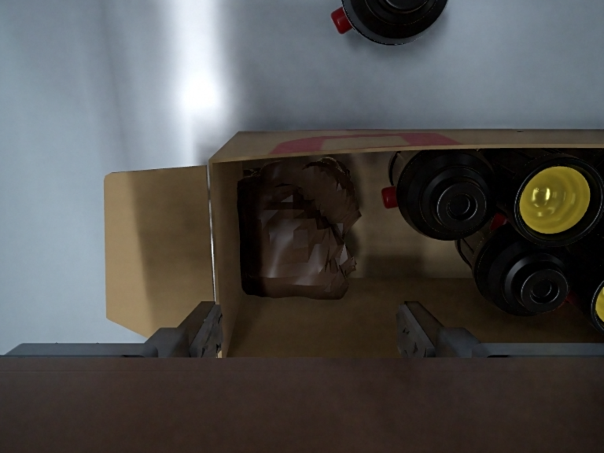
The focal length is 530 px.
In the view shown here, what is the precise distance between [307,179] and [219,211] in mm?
59

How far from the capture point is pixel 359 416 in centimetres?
6.7

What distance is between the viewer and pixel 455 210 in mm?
197

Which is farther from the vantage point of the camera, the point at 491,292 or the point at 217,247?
the point at 491,292

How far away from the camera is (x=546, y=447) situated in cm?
6.0

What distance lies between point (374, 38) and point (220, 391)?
15.5 cm

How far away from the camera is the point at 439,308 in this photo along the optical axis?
0.24 m

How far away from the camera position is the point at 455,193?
7.57 inches

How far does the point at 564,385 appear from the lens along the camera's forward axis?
7.6 centimetres

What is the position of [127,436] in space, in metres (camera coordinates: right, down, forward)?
(-0.021, 0.025, 0.062)

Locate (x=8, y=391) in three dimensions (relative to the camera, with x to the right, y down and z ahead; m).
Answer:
(-0.041, 0.023, 0.074)

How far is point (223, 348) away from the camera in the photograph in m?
0.20

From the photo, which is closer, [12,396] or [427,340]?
[12,396]

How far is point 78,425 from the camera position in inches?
2.56

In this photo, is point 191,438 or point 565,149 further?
point 565,149

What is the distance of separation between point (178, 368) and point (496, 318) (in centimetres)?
18.5

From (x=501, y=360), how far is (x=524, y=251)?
13.7 cm

